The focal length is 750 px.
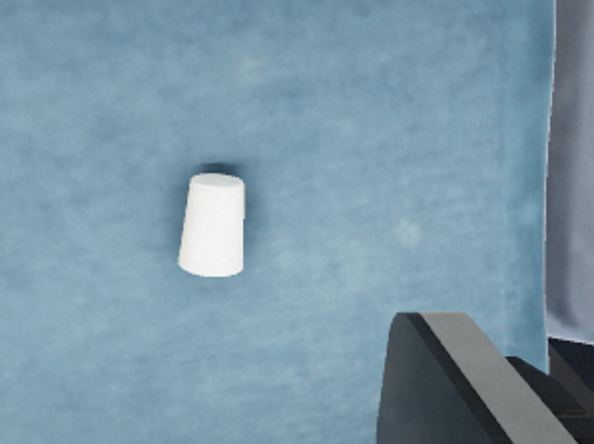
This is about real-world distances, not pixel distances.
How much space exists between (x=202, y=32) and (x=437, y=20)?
0.066m

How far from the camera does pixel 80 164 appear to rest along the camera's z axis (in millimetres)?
223

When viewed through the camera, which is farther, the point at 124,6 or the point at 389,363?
the point at 124,6

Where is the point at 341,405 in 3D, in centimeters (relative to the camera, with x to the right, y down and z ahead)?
(1.6, 6.6, 27.3)

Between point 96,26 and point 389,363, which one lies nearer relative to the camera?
point 389,363

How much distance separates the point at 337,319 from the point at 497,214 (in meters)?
0.060

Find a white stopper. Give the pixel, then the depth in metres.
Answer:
(202, 229), 0.220 metres

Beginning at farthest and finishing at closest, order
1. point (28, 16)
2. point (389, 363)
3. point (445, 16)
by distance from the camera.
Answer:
point (445, 16) > point (28, 16) > point (389, 363)

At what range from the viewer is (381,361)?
0.879 feet

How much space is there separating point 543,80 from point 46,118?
5.72 inches

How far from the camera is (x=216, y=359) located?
257 millimetres

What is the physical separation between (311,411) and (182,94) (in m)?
0.123

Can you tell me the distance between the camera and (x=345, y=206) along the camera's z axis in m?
0.243

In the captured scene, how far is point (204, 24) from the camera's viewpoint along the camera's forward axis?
0.215 m

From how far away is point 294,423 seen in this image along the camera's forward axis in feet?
0.894

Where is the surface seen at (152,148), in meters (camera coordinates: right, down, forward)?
(-0.044, -0.022, 0.225)

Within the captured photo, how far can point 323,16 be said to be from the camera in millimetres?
220

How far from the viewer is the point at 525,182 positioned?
0.250 meters
